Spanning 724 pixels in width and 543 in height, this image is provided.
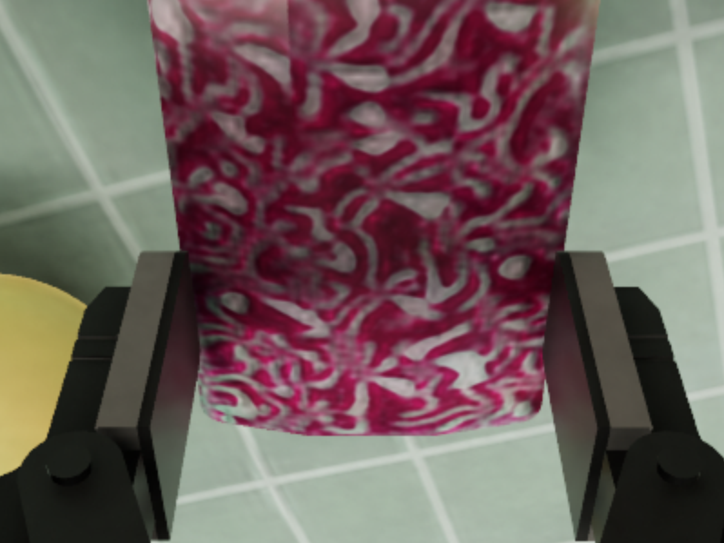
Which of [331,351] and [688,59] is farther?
[688,59]

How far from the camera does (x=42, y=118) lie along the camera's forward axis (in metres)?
0.211

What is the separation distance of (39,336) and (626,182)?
4.57 inches

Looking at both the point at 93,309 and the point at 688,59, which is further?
the point at 688,59

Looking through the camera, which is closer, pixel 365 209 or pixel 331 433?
pixel 365 209

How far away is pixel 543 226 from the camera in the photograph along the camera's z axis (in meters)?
0.158

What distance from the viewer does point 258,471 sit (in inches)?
10.86

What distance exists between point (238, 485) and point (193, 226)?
0.135 m

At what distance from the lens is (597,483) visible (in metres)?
0.140

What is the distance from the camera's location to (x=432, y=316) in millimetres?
165

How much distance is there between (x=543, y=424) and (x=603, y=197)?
6.6cm

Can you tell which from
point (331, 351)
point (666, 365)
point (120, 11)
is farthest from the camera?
point (120, 11)

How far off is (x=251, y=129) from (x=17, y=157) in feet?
0.289

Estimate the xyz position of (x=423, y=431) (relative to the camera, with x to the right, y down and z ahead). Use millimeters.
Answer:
(10, 26, 181)

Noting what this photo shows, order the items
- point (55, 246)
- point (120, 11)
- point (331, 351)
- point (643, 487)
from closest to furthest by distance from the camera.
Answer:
point (643, 487) < point (331, 351) < point (120, 11) < point (55, 246)

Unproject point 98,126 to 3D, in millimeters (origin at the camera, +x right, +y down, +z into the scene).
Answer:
(-50, -28, 212)

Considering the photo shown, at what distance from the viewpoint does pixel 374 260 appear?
0.520ft

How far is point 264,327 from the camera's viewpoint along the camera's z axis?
0.168 m

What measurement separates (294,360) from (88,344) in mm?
34

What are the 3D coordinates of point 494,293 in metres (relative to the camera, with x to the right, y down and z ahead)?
(0.020, 0.003, 0.164)

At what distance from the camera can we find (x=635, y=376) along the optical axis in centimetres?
14.0

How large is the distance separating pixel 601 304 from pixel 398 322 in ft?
0.102

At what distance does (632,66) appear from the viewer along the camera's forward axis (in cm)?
20.3
